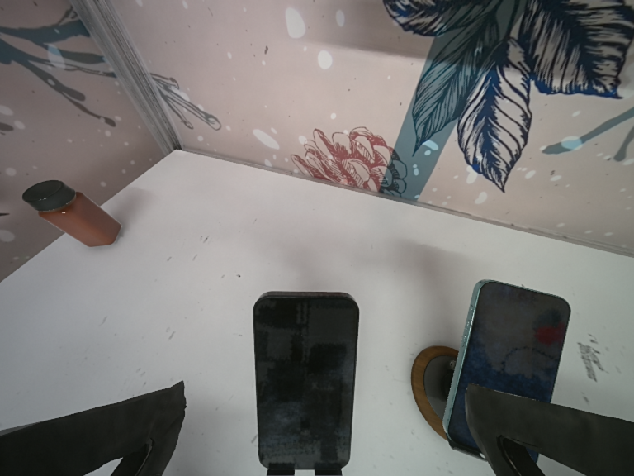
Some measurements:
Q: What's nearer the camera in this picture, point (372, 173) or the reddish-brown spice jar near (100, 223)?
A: The reddish-brown spice jar near (100, 223)
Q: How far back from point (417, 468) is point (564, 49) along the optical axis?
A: Approximately 43 millimeters
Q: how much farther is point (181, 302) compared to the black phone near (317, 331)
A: Approximately 152 millimeters
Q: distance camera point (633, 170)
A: Approximately 312 millimeters
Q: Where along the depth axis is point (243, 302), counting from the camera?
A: Approximately 292 millimeters
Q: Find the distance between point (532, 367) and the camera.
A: Approximately 170 millimeters
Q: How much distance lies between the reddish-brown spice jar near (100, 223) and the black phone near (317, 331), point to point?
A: Approximately 395 millimeters
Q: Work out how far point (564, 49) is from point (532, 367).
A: Approximately 369 millimeters
